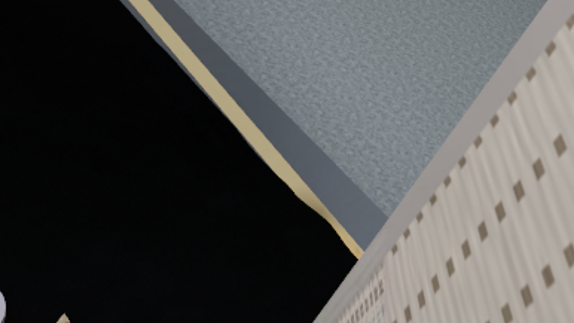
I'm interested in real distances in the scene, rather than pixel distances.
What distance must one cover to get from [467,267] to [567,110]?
14.3cm

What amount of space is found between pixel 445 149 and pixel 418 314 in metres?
0.13

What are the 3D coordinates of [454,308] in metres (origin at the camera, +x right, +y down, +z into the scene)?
(0.121, 0.106, 0.598)

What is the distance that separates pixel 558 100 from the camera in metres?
0.51

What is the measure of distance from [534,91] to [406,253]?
0.646 ft

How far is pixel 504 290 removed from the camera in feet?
1.78

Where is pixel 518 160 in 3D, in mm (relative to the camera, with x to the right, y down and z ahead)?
(154, -1, 547)

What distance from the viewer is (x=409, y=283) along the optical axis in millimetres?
668

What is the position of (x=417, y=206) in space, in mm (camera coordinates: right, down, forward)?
(106, 36, 672)

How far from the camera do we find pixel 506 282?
54.1 cm

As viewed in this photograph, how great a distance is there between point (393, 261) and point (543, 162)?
0.21 metres

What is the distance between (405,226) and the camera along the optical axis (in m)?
0.69

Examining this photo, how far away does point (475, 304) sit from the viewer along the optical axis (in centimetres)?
57.3

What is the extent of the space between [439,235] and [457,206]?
0.03 metres

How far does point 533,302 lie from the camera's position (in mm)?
512

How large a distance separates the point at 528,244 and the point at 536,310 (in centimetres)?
4.2

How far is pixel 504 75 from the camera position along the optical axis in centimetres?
57.4

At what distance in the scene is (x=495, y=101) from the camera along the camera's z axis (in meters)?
0.58
